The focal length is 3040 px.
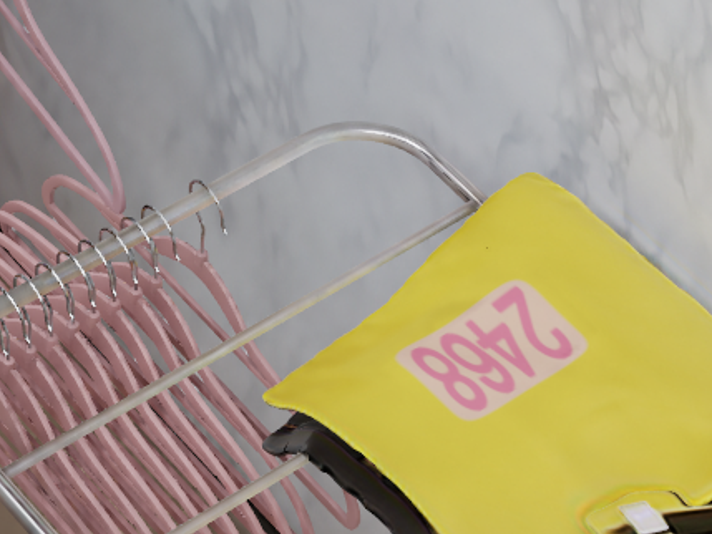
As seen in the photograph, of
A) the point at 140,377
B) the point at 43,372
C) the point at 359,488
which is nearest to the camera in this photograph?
the point at 359,488

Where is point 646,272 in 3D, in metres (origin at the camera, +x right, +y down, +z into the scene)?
(0.216, 0.004, 2.259)

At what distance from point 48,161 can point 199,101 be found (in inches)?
14.79

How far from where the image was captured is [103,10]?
2.92 m

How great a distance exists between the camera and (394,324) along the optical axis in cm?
223.7

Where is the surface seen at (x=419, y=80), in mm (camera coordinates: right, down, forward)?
(52, -154, 2503)

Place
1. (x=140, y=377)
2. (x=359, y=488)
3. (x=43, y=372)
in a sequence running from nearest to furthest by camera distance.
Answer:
(x=359, y=488) < (x=43, y=372) < (x=140, y=377)

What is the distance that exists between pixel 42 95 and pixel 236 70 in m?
0.42

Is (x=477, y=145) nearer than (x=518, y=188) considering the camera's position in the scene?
No

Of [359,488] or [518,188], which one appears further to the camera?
[518,188]

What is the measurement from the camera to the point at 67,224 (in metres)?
2.52

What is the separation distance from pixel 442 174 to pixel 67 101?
0.83m

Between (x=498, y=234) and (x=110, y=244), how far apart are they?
0.29m

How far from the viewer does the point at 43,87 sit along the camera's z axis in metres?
3.10

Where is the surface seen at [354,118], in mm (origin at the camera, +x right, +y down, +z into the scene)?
(-1, -128, 2618)

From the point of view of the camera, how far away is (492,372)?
7.137 ft

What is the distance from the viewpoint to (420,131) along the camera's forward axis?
2537 mm

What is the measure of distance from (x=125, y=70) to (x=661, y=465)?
37.76 inches

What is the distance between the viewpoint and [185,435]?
7.579 feet

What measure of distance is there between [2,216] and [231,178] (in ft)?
0.81

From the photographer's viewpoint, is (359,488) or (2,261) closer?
(359,488)

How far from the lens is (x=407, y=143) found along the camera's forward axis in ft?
7.70

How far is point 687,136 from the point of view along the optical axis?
7.307 feet
